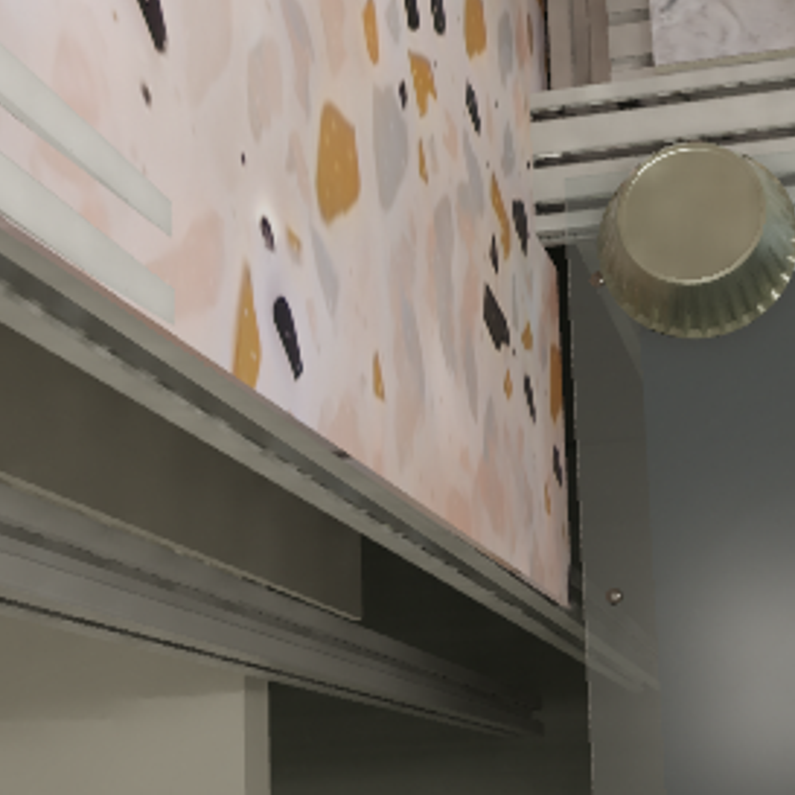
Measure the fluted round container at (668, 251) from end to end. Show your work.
Physical size ≈ 11.3 cm
Opposite edges: (626, 312), (768, 170)
Size in the image = √((768 − 626)² + (312 − 170)²) = 201 px
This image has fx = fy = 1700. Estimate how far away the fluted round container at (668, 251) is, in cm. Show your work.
Depth = focal length × physical size ÷ size in the image = 1700 × 11.3 ÷ 201 = 95.6 cm
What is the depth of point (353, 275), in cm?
64.0
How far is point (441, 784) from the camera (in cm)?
175.9
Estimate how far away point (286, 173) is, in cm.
57.1
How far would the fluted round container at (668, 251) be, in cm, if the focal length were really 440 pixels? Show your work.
Depth = focal length × physical size ÷ size in the image = 440 × 11.3 ÷ 201 = 24.7 cm
